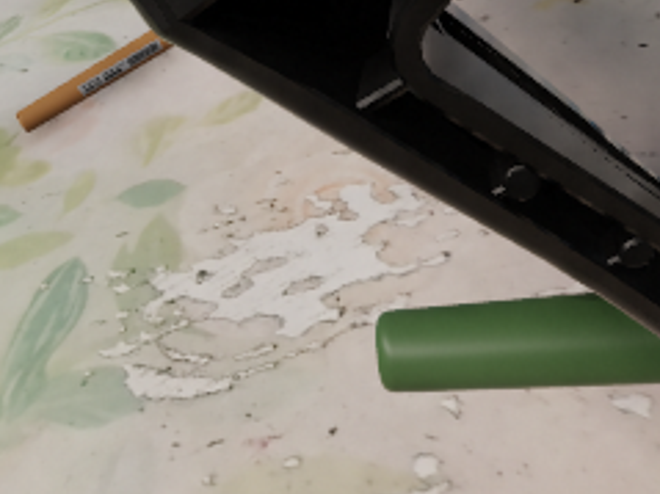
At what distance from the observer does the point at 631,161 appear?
88mm

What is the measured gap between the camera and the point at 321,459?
19.2cm

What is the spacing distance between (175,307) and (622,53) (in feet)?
0.59

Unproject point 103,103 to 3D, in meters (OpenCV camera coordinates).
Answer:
(-0.102, -0.064, 0.328)

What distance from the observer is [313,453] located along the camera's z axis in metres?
0.19

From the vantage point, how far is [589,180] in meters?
0.06

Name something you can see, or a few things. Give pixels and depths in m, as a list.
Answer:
- dark orange pen (122, 59): 0.332 m

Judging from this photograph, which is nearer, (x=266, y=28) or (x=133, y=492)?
(x=266, y=28)

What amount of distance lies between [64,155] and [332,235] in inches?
5.24

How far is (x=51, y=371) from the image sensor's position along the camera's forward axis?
22.9 cm

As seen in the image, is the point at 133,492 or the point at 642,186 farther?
the point at 133,492

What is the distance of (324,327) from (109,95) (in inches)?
6.89

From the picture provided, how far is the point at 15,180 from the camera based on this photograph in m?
0.30

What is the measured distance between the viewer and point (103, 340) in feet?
0.76

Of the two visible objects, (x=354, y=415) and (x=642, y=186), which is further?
(x=354, y=415)

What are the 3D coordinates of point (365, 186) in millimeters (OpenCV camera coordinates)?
(11, -21, 257)

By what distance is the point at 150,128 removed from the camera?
0.31 m

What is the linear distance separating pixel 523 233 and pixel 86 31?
36.0 centimetres
